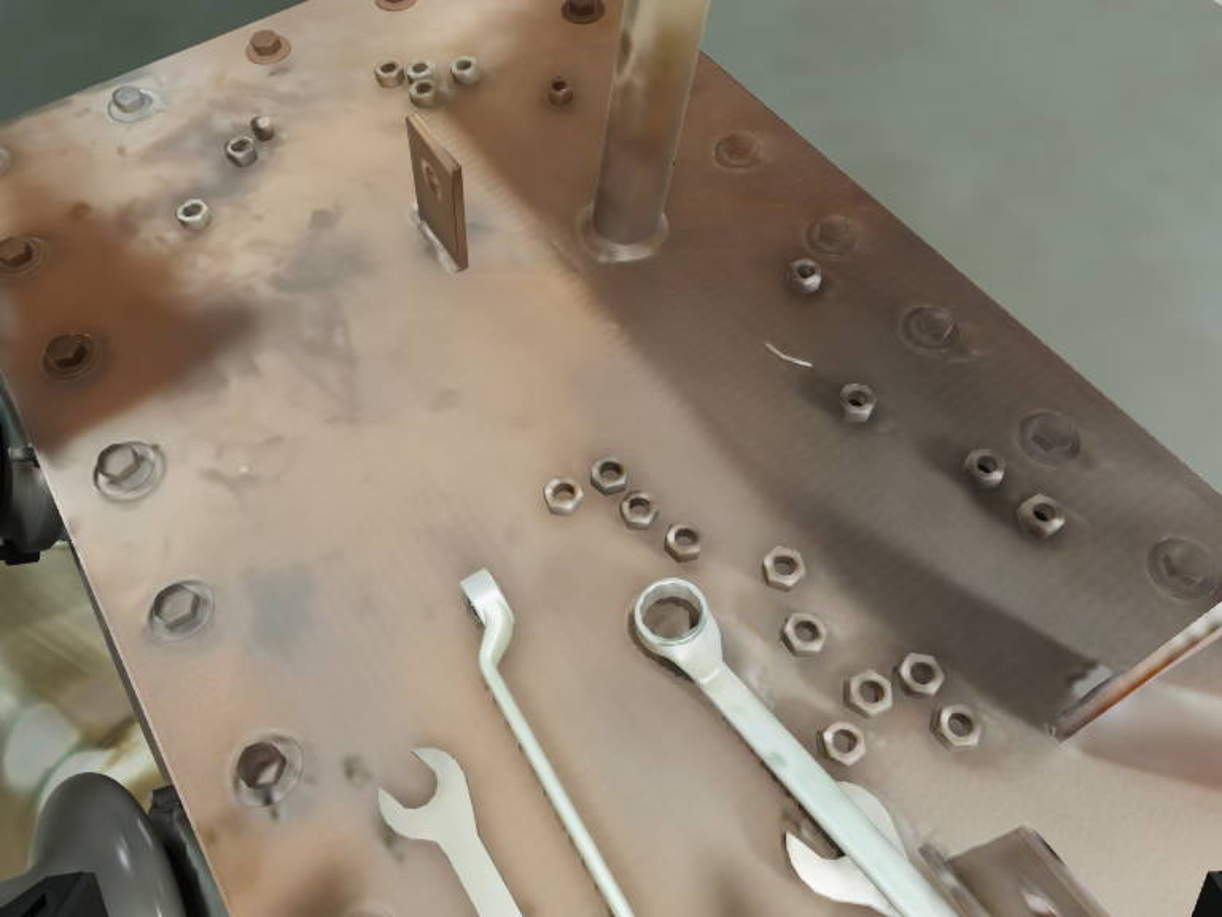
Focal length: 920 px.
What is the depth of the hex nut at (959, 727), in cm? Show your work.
True span ~ 1.6 cm
Endpoints: (932, 727), (981, 727)
Span in the image = 981 - 932 = 49 px
Distance from the camera = focal length * true span / span in the image = 920 * 1.6 / 49 = 30.0 cm
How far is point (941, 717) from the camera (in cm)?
31.3
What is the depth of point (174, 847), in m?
0.35
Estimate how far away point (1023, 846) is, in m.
0.24
